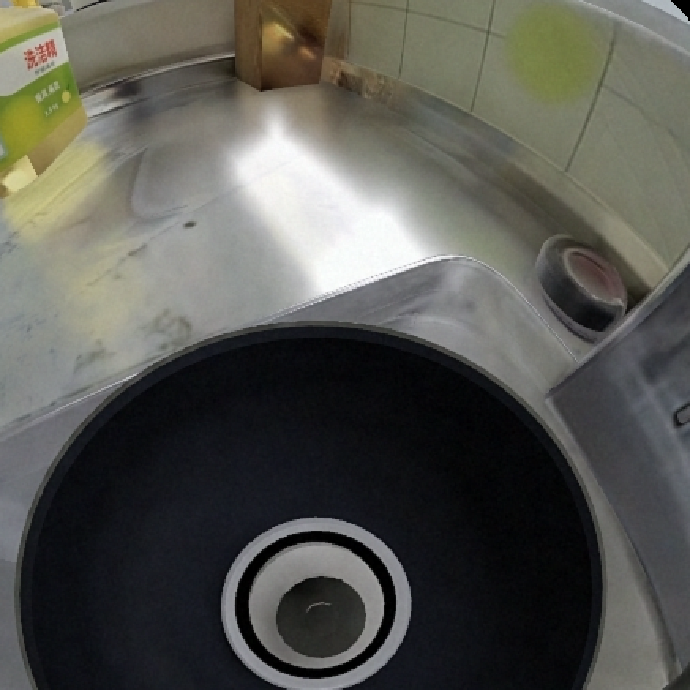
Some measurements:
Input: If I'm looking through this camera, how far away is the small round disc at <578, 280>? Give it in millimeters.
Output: The camera is 165 millimeters from the small round disc at <578, 280>.
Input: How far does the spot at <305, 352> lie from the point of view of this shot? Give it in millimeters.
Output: Roughly 40 millimeters.
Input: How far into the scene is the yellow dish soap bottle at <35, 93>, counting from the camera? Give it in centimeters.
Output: The depth is 18 centimeters.
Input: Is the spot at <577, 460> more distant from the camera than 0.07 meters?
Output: yes
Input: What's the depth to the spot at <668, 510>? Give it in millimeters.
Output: Maybe 87 millimeters.
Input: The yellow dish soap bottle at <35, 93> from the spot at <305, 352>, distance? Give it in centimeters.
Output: Best guess: 38 centimeters.
